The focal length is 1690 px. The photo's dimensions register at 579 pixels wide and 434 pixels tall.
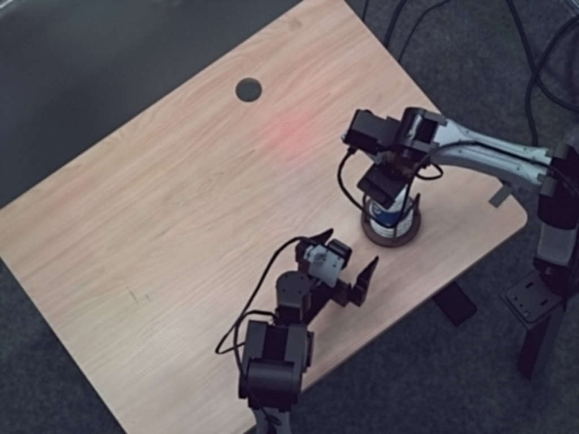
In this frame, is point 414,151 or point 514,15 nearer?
point 414,151

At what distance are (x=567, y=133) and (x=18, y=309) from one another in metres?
1.255

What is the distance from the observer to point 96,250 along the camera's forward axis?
3.032m

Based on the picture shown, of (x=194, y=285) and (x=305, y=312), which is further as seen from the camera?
(x=194, y=285)

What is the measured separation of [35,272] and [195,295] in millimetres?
294

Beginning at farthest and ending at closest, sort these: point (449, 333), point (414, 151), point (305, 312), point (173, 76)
point (173, 76), point (449, 333), point (305, 312), point (414, 151)

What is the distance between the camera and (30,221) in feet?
10.032

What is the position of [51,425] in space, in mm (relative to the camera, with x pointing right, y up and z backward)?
(-500, -437, -3538)

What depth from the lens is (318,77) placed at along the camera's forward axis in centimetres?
312.9

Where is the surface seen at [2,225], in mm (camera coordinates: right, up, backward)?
(-520, -16, -3057)

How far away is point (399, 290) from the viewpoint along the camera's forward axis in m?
2.978

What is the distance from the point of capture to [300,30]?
316.4 cm

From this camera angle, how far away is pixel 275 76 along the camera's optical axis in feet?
10.281

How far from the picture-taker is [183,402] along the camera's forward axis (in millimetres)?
2927

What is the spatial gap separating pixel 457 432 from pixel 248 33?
1.021 metres

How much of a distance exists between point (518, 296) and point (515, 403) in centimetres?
61.8

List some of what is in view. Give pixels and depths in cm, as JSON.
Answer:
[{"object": "brown round cup holder", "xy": [397, 242], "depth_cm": 299.5}]

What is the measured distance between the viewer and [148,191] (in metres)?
3.066
